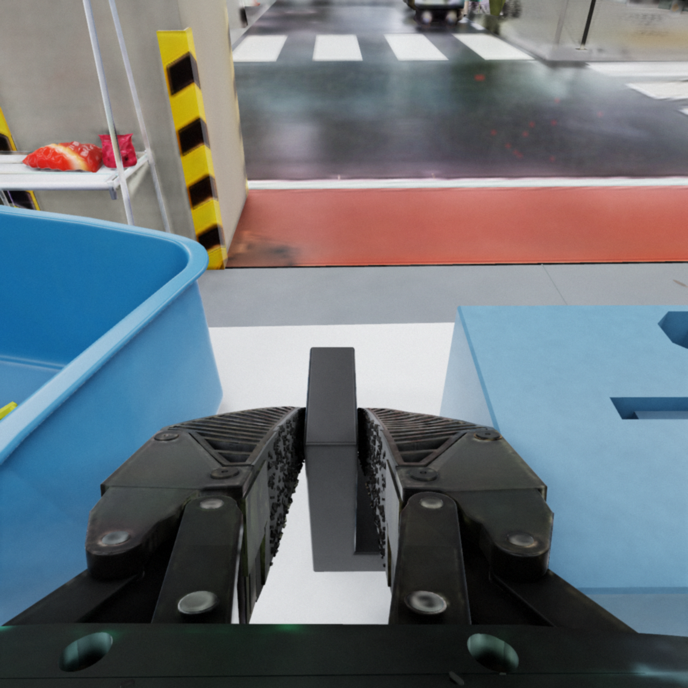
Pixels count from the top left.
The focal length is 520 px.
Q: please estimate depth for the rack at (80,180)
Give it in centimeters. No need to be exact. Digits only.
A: 151
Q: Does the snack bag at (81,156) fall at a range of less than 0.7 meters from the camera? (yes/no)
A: no
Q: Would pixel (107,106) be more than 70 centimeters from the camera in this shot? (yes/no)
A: yes
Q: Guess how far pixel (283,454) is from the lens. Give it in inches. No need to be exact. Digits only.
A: 5
